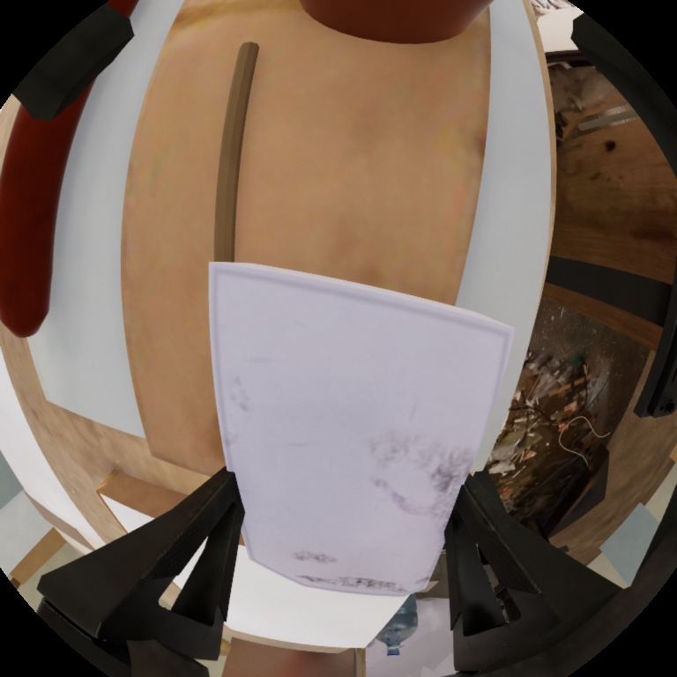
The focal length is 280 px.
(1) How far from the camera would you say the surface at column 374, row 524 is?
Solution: The surface at column 374, row 524 sits about 83 millimeters away.
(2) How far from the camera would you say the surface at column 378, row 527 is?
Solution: The surface at column 378, row 527 sits about 83 millimeters away.
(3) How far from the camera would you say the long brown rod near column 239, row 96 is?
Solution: The long brown rod near column 239, row 96 sits about 83 millimeters away.
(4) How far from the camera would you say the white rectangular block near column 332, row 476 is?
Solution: The white rectangular block near column 332, row 476 sits about 79 millimeters away.
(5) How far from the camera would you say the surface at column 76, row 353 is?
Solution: The surface at column 76, row 353 sits about 156 millimeters away.
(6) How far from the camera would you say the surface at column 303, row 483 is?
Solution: The surface at column 303, row 483 sits about 81 millimeters away.
